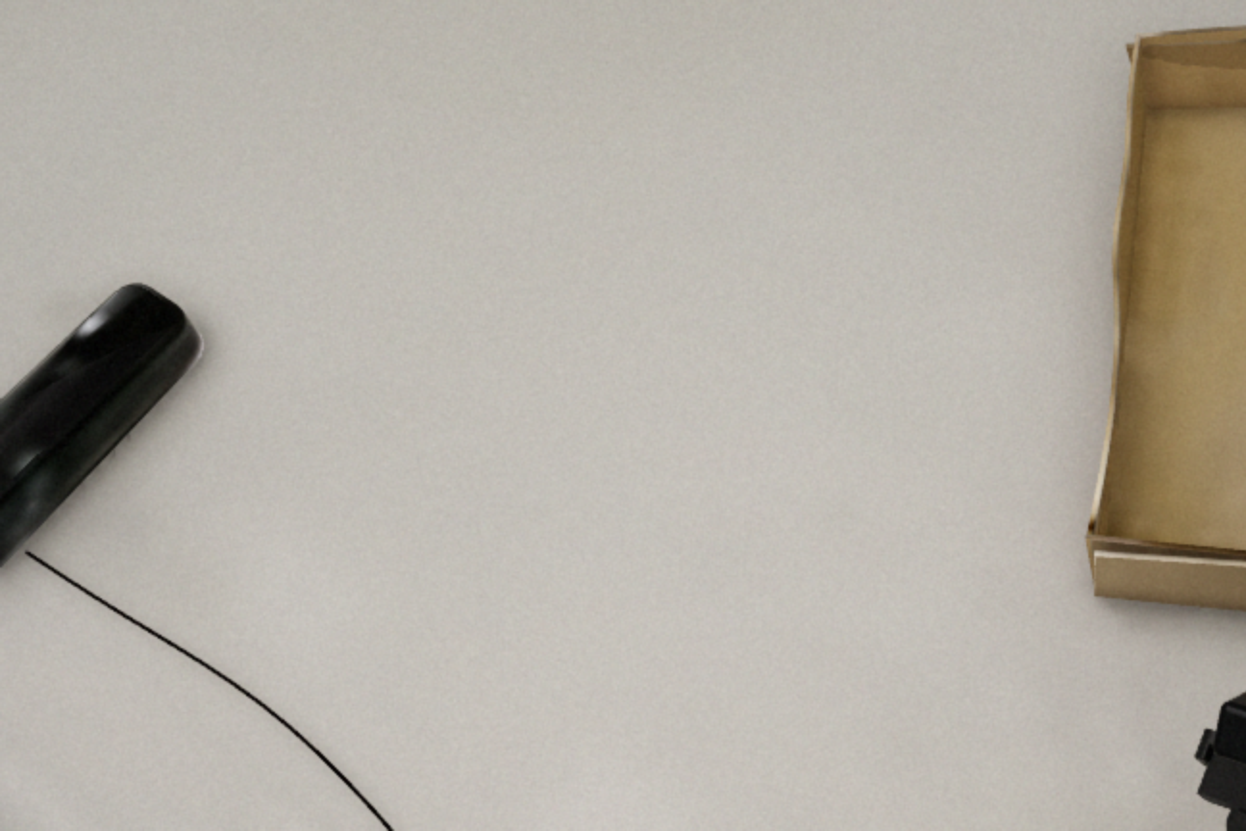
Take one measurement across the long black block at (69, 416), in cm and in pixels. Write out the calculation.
Real size ≈ 6.7 cm
Opposite edges: (25, 375), (109, 454)
Size in the image = √((109 - 25)² + (454 - 375)²) = 115 px
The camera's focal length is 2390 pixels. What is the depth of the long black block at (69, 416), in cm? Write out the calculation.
Distance from the camera = focal length · real size / size in the image = 2390 · 6.7 / 115 = 139.2 cm
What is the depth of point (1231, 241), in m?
1.348
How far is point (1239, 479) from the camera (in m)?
1.272
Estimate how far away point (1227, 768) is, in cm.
99.4
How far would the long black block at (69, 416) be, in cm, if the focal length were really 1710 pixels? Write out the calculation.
Distance from the camera = focal length · real size / size in the image = 1710 · 6.7 / 115 = 99.6 cm
